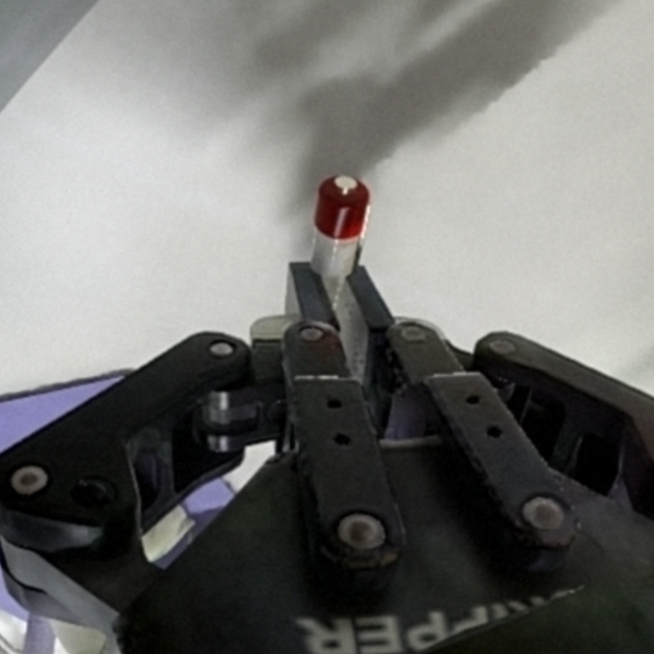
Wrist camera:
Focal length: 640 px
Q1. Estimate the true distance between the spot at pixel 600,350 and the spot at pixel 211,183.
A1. about 18.5 cm

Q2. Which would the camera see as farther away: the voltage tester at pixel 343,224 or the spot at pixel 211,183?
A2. the spot at pixel 211,183

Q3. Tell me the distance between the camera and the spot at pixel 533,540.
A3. about 7.7 cm

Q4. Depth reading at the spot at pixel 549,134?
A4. about 17.8 cm

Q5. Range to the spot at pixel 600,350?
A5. about 26.4 cm

